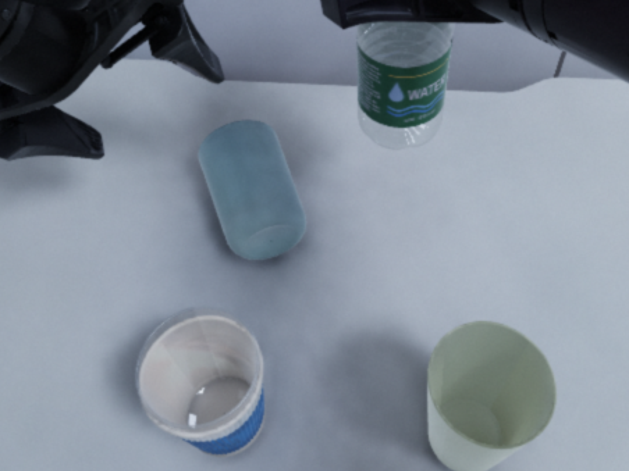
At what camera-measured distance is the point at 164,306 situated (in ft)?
1.753

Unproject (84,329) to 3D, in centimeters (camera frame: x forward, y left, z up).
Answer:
(52.8, 18.3, -7.4)

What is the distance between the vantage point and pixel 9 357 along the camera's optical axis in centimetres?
52.0

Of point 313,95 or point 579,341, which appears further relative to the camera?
point 313,95

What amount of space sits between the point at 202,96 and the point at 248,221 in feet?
0.710

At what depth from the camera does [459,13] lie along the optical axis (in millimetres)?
267

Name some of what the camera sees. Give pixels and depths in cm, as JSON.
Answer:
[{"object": "blue sleeved cup", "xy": [248, 418], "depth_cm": 41.6}, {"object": "teal cup", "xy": [256, 188], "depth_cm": 50.6}, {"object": "light green cup", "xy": [494, 377], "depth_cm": 43.6}, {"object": "clear plastic inner cup", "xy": [188, 385], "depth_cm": 47.4}]

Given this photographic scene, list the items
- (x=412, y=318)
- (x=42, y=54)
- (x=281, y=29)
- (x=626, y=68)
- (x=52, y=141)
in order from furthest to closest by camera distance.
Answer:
(x=281, y=29)
(x=412, y=318)
(x=52, y=141)
(x=42, y=54)
(x=626, y=68)

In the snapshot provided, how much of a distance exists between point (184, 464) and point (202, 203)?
22.3 cm

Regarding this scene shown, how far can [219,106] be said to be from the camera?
2.125ft

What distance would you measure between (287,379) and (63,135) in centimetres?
23.8

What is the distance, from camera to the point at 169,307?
533 mm

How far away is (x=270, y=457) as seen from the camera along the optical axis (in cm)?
46.7

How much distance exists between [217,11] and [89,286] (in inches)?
11.32

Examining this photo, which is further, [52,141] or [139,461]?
[139,461]

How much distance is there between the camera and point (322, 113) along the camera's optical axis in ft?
2.082

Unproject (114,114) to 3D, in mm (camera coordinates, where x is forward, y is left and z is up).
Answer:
(650, 201, 123)

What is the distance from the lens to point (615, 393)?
473mm
